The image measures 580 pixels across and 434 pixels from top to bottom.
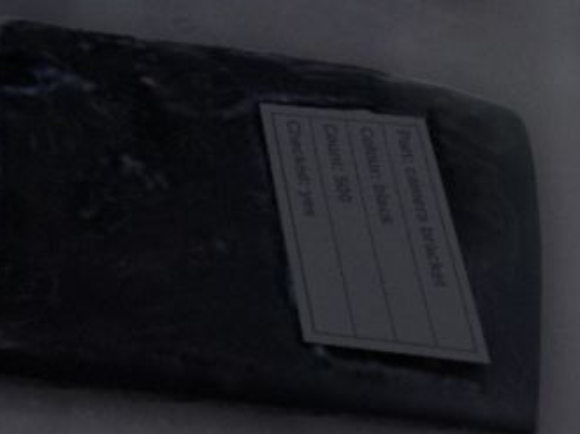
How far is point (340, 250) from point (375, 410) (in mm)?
49

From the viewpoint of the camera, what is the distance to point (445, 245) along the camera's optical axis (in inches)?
15.91

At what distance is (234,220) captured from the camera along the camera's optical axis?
39.3cm

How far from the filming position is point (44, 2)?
0.448m

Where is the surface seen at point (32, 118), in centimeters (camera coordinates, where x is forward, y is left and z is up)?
(39.9, 7.5, 2.9)

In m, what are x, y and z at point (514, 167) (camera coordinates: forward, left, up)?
(0.436, -0.070, 0.015)

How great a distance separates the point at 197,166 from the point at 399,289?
0.069 m

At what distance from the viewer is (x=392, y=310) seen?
1.257 ft

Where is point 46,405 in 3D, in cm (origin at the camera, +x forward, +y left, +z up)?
(34.9, 6.2, -4.8)

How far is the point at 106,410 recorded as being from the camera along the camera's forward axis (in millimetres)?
352

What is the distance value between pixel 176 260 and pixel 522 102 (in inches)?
6.03

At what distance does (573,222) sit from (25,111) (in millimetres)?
174

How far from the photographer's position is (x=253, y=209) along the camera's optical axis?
39.6 centimetres

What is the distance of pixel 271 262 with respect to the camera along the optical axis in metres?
0.385

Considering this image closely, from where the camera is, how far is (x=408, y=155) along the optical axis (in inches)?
16.73

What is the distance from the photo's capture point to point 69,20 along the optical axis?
445mm

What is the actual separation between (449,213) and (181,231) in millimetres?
83
